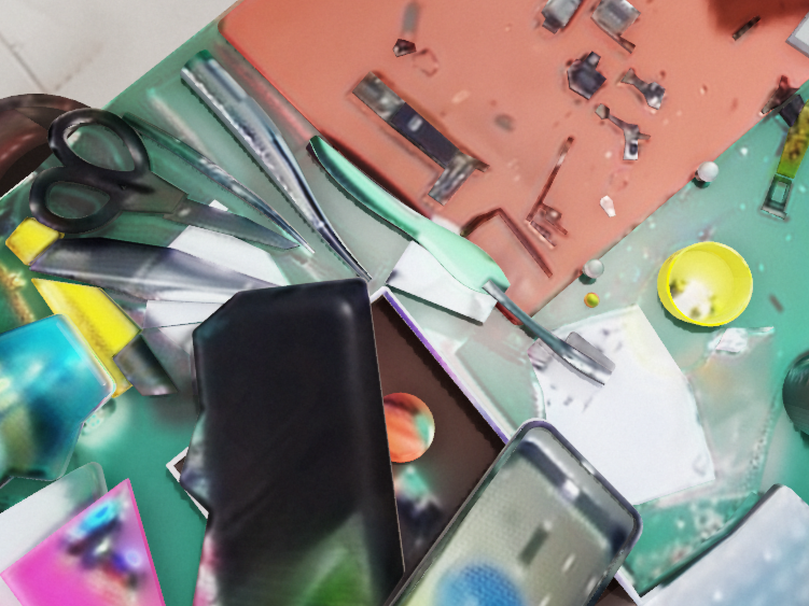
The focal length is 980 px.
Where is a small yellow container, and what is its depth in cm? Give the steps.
Location: (721, 275)
Opposite edges: (657, 284), (752, 284)
Size in the image = 752 - 657 = 95 px
Actual size ≈ 4.5 cm
Distance = focal length × actual size / size in the image = 980 × 4.5 / 95 = 46.4 cm
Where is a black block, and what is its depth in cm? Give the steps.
Location: (291, 426)
Opposite edges: (181, 472), (391, 456)
Size in the image = √((391 - 181)² + (472 - 456)²) = 211 px
Actual size ≈ 9.9 cm
Distance = focal length × actual size / size in the image = 980 × 9.9 / 211 = 46.0 cm
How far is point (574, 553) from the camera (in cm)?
44.6
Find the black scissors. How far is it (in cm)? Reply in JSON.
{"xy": [137, 183], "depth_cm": 51.4}
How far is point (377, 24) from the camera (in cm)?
51.3
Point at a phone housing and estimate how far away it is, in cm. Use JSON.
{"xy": [557, 510], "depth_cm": 44.8}
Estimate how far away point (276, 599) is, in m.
0.451
